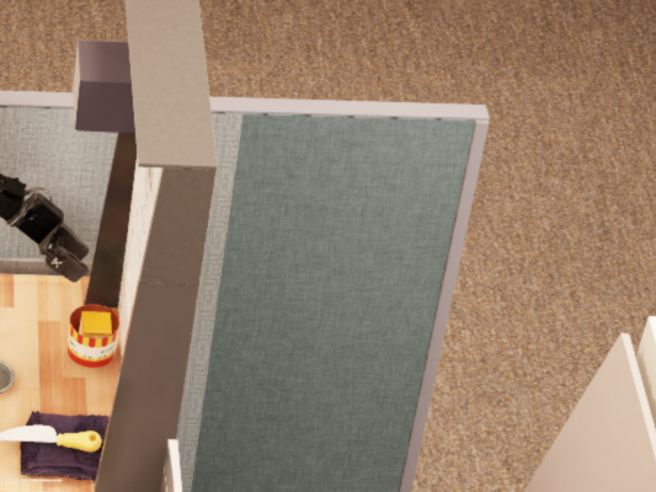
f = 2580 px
depth of the knife at (31, 436)
Reply in plain English.
=> That's 3.18 m.
What's the depth to the spot at (528, 217)? Reply in plain English.
=> It's roughly 4.49 m from the lens.
From where this photo was taken, how far away is the spot at (200, 54)? Reply in plain English.
=> About 2.96 m.
Taking the spot at (187, 338) as the reference, how far behind it is the spot at (305, 219) in depth? Reply in plain English.
=> 0.49 m behind.
From the camera's point of view, is the yellow cheese wedge at (92, 320) more than 2 m away?
=> Yes
In the actual world, the knife at (31, 436) is how far from the spot at (305, 219)? Reply in plain English.
=> They're about 0.52 m apart.
